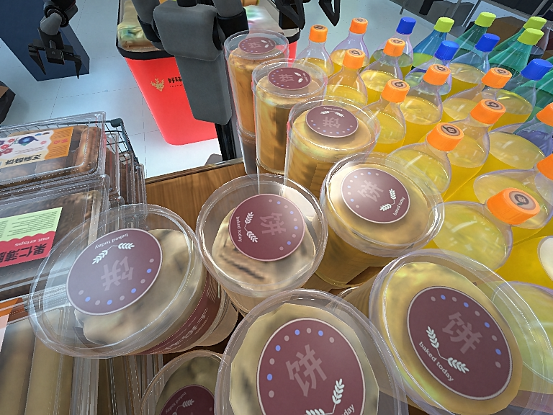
the pastry box at (46, 156) camera range = 36.9 centimetres
point-to-point distance point (317, 130)–the pastry box at (46, 156) = 44.5 centimetres
point (11, 218) depth estimate = 29.6 centimetres
nearer item, point (297, 413) vs point (53, 153) = point (297, 413)
measured distance point (374, 192) to point (53, 153) = 50.4 centimetres
distance camera to point (374, 192) = 21.7 centimetres
